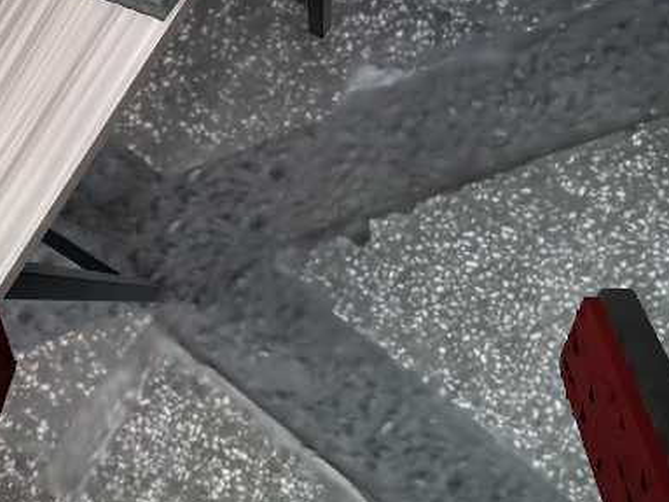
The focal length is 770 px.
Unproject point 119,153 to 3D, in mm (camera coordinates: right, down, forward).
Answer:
(-235, -107, 828)

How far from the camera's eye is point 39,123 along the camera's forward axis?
1.276ft

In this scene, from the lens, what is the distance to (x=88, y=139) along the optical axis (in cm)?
38.9

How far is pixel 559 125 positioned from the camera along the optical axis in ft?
2.759

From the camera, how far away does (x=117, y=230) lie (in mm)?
822

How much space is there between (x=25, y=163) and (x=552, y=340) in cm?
59.8

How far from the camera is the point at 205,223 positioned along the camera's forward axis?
82.5cm

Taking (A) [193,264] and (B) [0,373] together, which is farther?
(A) [193,264]

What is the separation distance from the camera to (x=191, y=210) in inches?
32.52

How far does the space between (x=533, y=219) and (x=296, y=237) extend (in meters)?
0.253

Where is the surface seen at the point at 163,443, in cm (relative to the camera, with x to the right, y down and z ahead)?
(-18.2, 20.5, 80.7)

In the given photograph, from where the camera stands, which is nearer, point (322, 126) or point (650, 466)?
point (650, 466)

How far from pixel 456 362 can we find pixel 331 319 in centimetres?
14.0

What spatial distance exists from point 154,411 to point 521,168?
47.0cm

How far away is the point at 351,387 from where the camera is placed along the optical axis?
818mm

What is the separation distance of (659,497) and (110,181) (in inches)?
31.23

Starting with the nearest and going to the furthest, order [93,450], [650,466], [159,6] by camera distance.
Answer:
[650,466] → [159,6] → [93,450]

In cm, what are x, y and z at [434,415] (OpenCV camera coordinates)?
(10.5, 17.3, 81.6)

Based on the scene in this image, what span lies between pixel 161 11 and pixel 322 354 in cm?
49.2

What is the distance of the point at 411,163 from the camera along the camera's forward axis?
83.4 centimetres

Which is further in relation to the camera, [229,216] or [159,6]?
[229,216]

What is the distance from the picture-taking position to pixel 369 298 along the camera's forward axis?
2.688 feet

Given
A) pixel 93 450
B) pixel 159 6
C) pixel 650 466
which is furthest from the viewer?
pixel 93 450
